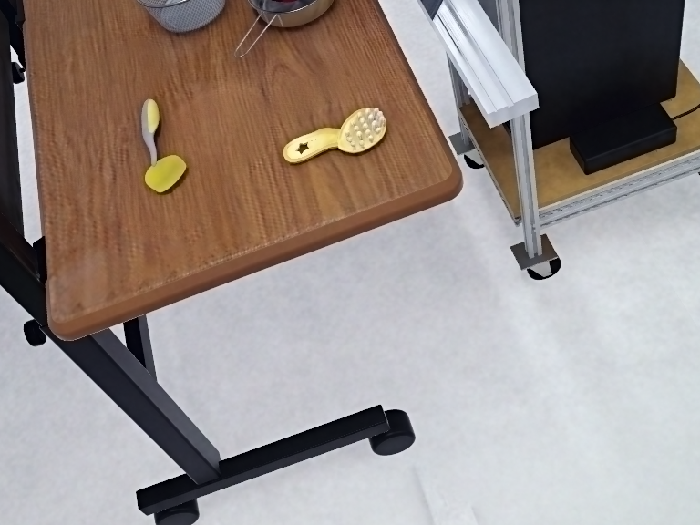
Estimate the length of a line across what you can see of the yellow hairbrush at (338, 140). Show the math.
Physical span ≈ 10.1 cm
Opposite edges: (289, 163), (385, 119)
Apparent span = √((385 − 289)² + (163 − 119)²) = 106 px
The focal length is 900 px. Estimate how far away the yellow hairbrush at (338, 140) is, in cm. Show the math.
Depth = focal length × physical span ÷ apparent span = 900 × 10.1 ÷ 106 = 85.8 cm
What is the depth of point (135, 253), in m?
0.882
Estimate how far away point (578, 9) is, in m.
1.186
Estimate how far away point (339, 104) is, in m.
0.917
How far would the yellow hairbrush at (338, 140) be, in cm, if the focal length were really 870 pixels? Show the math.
Depth = focal length × physical span ÷ apparent span = 870 × 10.1 ÷ 106 = 82.9 cm
